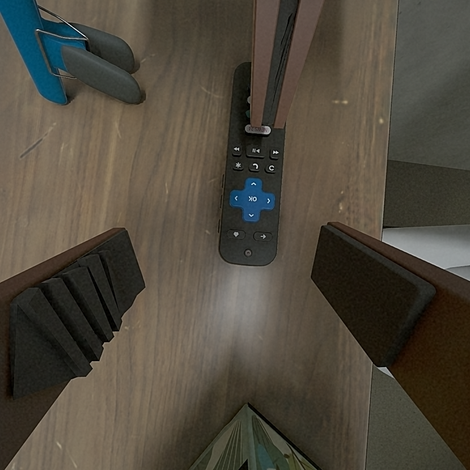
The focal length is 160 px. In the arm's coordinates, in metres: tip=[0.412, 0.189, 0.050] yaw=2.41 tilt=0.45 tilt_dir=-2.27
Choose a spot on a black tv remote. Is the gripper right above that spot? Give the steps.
Black tv remote: pixel (248, 209)
Spot straight below the gripper: (230, 250)
Error right in the picture ≈ 0.012 m
Error up in the picture ≈ 0.027 m
Picture right, in the arm's axes = (cos(yaw), sin(yaw)) = (cos(2.41), sin(2.41)) = (-0.744, 0.668)
Picture up, in the arm's axes = (-sin(yaw), cos(yaw)) = (-0.668, -0.744)
Move = error right × picture right + error up × picture up = 0.012 × (-0.744, 0.668) + 0.027 × (-0.668, -0.744) = (-0.027, -0.012) m
Goal = tip + move = (0.412, 0.189) + (-0.027, -0.012) = (0.385, 0.177) m
Distance to move = √((-0.027)² + (-0.012)²) = 0.030 m
Lined up (within 0.02 m)? 0.030 ≥ 0.02, so no
